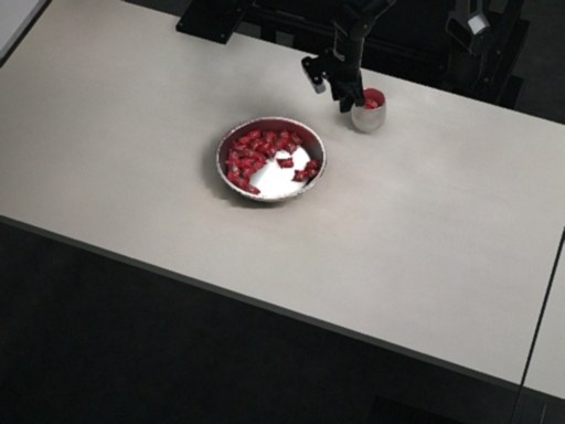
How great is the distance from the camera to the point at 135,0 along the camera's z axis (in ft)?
14.93

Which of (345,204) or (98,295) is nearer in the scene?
(345,204)

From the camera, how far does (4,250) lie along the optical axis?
153.81 inches

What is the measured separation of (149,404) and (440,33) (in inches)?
44.79

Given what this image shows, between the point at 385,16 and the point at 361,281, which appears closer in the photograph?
the point at 361,281

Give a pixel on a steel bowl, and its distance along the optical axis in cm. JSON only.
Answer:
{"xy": [275, 177], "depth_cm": 306.7}

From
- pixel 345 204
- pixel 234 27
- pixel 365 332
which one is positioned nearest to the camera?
pixel 365 332

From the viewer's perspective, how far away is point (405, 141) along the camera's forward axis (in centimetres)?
313.5

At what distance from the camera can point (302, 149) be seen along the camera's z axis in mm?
3118

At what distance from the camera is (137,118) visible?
10.432ft

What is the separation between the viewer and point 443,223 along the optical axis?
117.64 inches

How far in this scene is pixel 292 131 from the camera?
313.2 cm

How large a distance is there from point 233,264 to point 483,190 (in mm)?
551

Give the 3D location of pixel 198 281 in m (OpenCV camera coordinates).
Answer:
(-0.166, 0.136, 2.899)

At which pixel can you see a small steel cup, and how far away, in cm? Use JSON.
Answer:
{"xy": [373, 122], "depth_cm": 311.9}

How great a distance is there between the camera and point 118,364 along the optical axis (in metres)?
3.67

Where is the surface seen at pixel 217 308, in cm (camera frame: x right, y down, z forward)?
(-16.6, 24.8, 378.2)

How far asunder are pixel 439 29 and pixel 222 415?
1.06 meters

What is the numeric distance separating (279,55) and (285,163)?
1.131 ft
